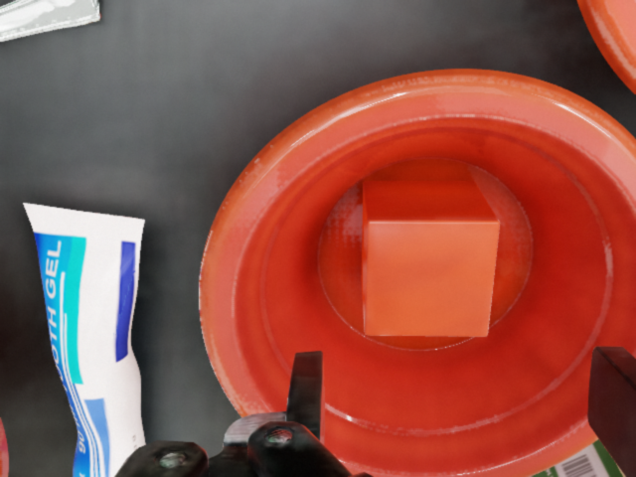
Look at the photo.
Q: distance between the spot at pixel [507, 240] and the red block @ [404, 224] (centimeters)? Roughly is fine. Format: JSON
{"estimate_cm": 7}
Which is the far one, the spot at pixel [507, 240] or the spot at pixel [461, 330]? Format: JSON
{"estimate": "spot at pixel [507, 240]"}
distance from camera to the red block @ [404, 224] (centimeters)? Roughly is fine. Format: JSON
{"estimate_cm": 22}
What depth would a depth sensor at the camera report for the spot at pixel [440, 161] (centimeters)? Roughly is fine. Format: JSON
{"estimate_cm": 26}
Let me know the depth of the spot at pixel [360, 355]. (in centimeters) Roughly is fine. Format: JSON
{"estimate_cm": 29}
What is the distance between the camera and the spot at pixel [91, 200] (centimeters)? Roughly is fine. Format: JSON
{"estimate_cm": 28}
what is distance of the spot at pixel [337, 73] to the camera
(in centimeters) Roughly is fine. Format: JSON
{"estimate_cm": 25}
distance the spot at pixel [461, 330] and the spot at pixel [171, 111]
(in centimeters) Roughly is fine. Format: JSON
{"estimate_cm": 14}
